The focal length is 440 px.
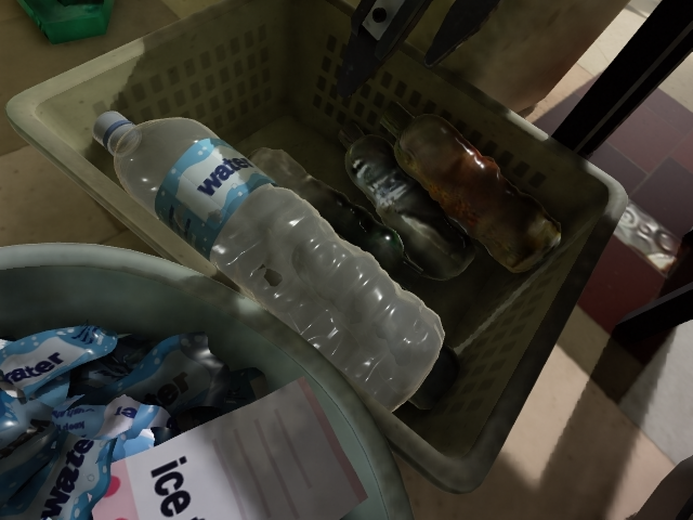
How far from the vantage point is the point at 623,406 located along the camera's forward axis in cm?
46.3

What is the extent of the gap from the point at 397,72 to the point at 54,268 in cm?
36.2

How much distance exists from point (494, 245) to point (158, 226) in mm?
309

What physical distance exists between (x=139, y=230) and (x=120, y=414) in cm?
12.5

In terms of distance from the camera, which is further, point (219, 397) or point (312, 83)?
point (312, 83)

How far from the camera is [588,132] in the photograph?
16.03 inches

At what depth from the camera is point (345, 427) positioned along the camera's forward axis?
0.903 ft

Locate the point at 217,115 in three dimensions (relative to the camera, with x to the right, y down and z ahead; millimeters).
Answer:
(-146, -163, 493)

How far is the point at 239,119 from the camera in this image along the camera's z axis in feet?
1.721

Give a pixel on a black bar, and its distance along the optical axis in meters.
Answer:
[630,64], 0.354 meters

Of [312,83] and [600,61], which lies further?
[600,61]

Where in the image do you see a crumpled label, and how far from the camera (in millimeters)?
(31, 369), 263 millimeters

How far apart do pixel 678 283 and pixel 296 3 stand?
574 mm

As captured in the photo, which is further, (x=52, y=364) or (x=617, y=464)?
(x=617, y=464)

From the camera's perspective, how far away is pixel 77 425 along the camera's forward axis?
25.3 cm

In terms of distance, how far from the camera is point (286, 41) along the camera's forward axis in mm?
505

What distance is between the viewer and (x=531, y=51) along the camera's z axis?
0.472m

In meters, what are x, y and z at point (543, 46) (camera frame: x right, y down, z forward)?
(0.216, -0.235, 0.481)

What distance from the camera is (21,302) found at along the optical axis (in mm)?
288
